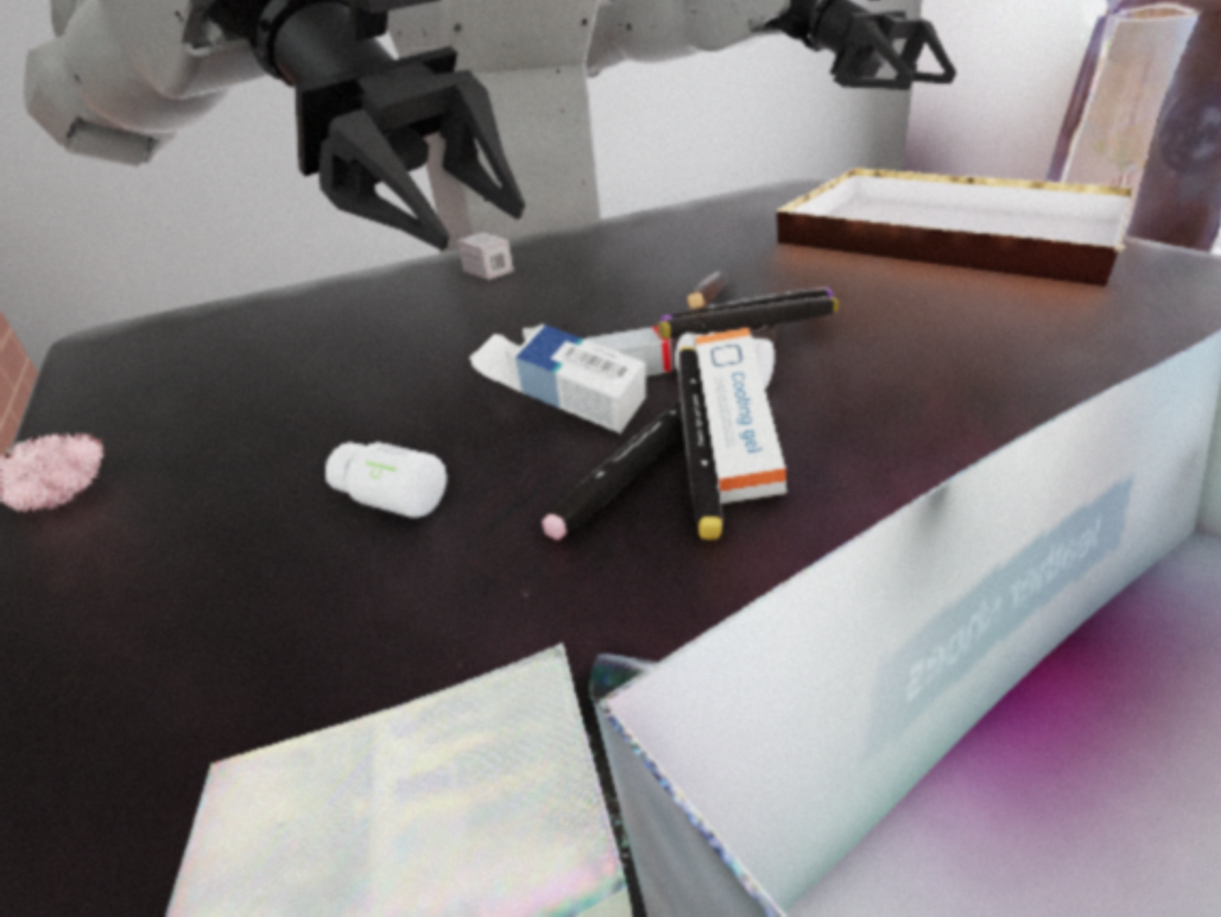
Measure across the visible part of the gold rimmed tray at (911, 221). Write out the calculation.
True size ≈ 34.7 cm
Edge pixels: (797, 197), (1122, 237)
Apparent size = √((1122 − 797)² + (237 − 197)²) = 327 px
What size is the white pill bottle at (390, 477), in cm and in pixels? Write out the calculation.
True size ≈ 6.1 cm
Edge pixels: (328, 462), (443, 491)
Apparent size = √((443 − 328)² + (491 − 462)²) = 119 px
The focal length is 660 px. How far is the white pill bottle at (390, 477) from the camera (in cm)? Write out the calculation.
Distance from the camera = focal length × true size ÷ apparent size = 660 × 6.1 ÷ 119 = 33.8 cm
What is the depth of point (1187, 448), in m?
0.283
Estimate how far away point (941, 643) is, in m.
0.207
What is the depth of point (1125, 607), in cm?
27.1
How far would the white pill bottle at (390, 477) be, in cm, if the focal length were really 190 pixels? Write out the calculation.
Distance from the camera = focal length × true size ÷ apparent size = 190 × 6.1 ÷ 119 = 9.7 cm
